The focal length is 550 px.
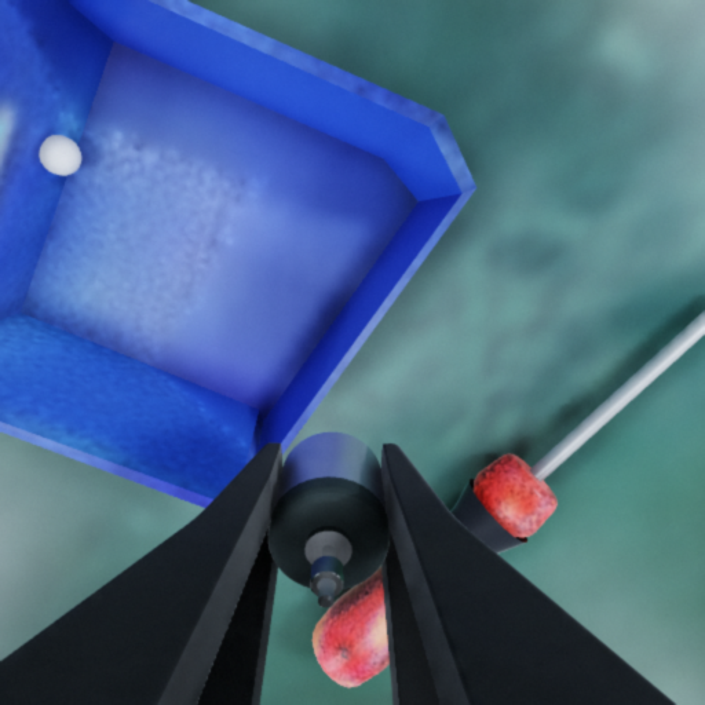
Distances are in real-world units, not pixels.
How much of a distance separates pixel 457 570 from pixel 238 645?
0.153 ft

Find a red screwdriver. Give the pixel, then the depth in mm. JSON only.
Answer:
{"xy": [496, 521], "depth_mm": 182}

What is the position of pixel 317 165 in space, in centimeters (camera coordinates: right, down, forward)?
(-1.1, -5.7, 16.9)

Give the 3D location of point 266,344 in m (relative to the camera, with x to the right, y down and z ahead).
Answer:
(-0.029, -0.003, 0.186)

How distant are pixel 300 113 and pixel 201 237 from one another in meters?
0.050

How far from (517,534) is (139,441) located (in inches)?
4.93

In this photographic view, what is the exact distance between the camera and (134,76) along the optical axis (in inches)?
6.32

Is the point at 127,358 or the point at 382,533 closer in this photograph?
the point at 382,533

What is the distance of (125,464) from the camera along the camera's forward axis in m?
0.144

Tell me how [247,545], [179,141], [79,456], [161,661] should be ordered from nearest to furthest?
[161,661], [247,545], [79,456], [179,141]

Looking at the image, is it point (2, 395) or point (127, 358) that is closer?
point (2, 395)

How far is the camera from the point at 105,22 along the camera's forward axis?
0.463 ft

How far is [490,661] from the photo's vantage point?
51 millimetres

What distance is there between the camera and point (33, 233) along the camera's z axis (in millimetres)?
167

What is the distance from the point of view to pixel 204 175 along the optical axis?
0.169 metres

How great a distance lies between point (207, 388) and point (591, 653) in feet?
0.514

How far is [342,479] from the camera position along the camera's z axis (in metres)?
0.095

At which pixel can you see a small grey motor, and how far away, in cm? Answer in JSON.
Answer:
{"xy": [333, 519], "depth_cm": 9.3}

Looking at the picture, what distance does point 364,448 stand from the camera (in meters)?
0.111
